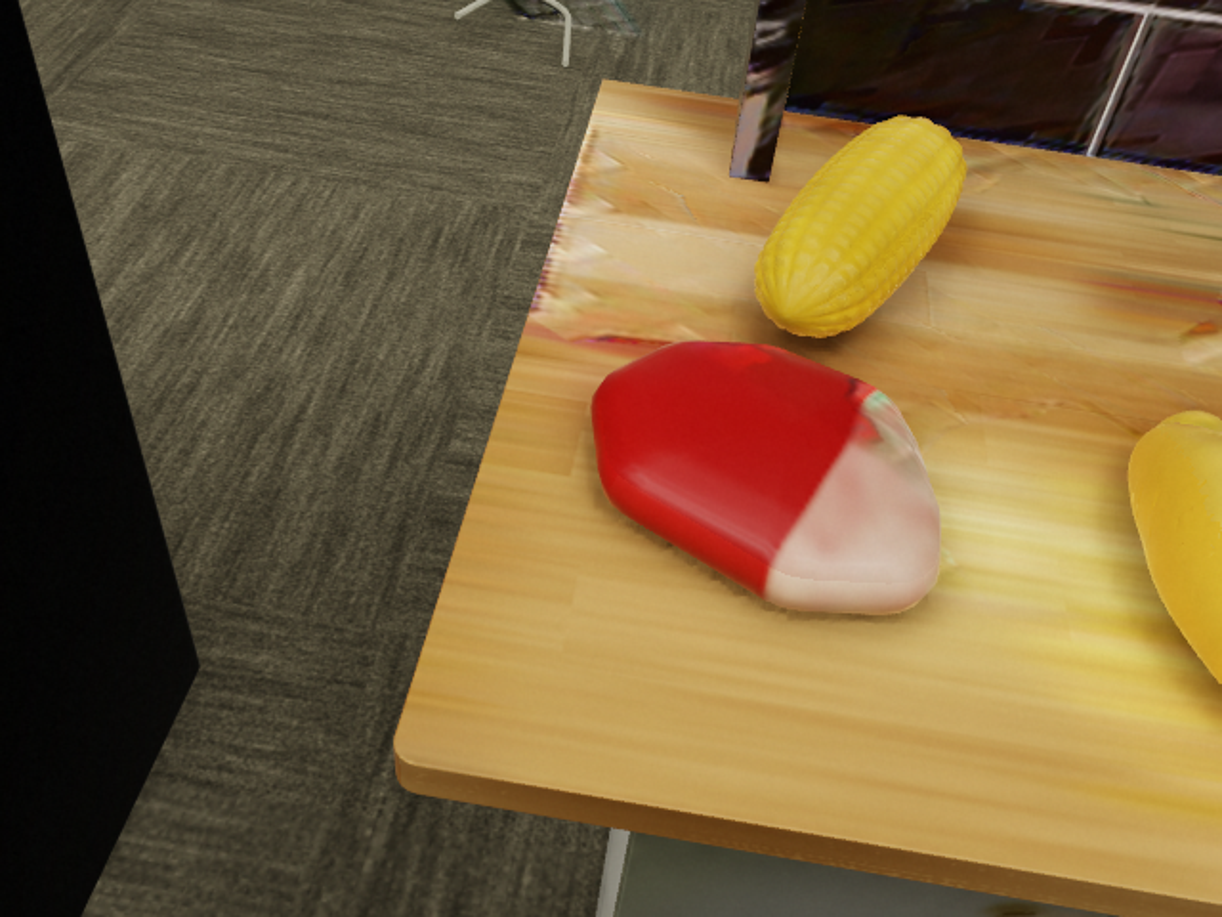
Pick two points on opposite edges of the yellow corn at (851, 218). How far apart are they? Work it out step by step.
Real size ≈ 3.5 cm
Opposite edges: (809, 181), (912, 271)
Size in the image = √((912 − 809)² + (271 − 181)²) = 137 px
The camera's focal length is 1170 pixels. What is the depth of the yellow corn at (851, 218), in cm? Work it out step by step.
Depth = focal length × real size ÷ size in the image = 1170 × 3.5 ÷ 137 = 29.9 cm
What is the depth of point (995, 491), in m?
0.258
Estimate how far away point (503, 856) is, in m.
0.778
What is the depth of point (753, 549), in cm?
22.2
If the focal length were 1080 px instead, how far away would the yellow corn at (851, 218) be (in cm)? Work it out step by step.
Depth = focal length × real size ÷ size in the image = 1080 × 3.5 ÷ 137 = 27.6 cm
